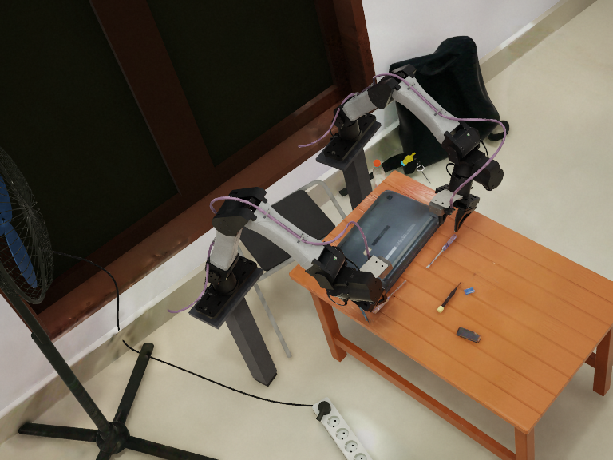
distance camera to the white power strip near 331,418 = 254 cm
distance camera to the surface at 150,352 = 284 cm
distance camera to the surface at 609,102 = 315 cm
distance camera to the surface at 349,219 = 246 cm
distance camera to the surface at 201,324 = 289 cm
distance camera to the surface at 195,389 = 273 cm
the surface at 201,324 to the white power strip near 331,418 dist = 59 cm
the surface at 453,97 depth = 298 cm
